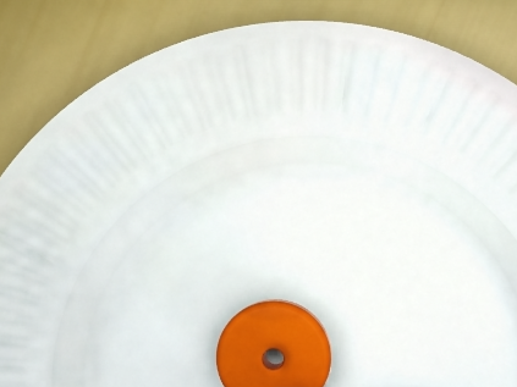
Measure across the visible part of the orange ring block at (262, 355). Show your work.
Physical span ≈ 3.6 cm
Opposite edges: (217, 372), (326, 331)
Span in the image = √((326 − 217)² + (372 − 331)²) = 116 px
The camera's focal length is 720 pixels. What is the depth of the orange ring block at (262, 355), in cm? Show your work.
Distance from the camera = focal length × physical span / span in the image = 720 × 3.6 / 116 = 22.3 cm
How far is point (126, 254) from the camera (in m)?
0.229
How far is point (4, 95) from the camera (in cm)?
22.9
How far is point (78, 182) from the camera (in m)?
0.216
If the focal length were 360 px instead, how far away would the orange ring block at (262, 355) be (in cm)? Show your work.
Distance from the camera = focal length × physical span / span in the image = 360 × 3.6 / 116 = 11.2 cm
